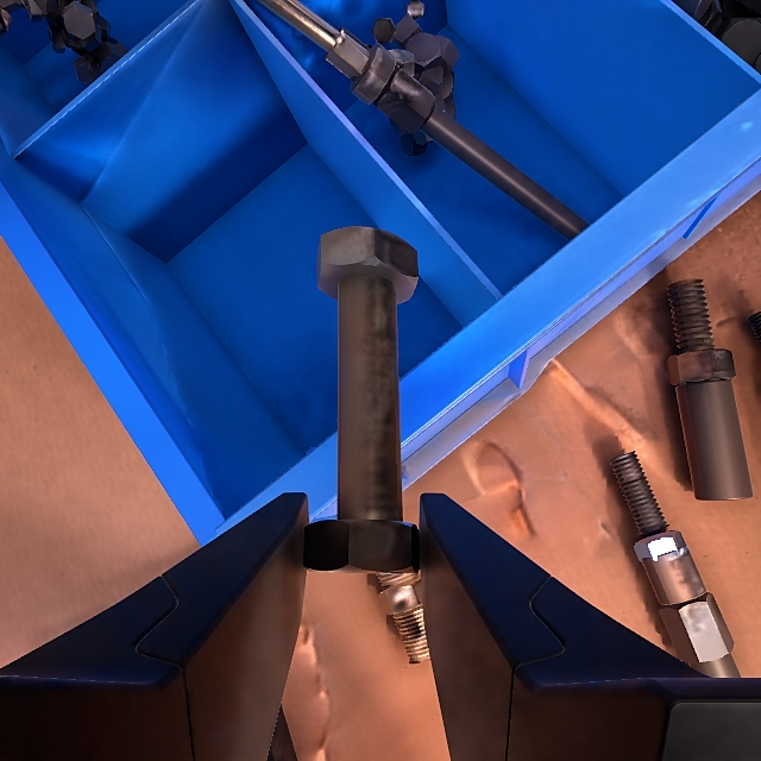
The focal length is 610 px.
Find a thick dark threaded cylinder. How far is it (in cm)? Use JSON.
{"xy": [718, 472], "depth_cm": 25.8}
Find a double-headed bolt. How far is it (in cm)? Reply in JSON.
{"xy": [376, 542], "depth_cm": 9.3}
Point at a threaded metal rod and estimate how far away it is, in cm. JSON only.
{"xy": [678, 574], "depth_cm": 25.7}
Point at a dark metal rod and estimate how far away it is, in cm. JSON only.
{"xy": [432, 120], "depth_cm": 25.4}
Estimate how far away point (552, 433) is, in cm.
29.5
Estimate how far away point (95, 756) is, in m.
0.040
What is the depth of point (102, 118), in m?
0.245
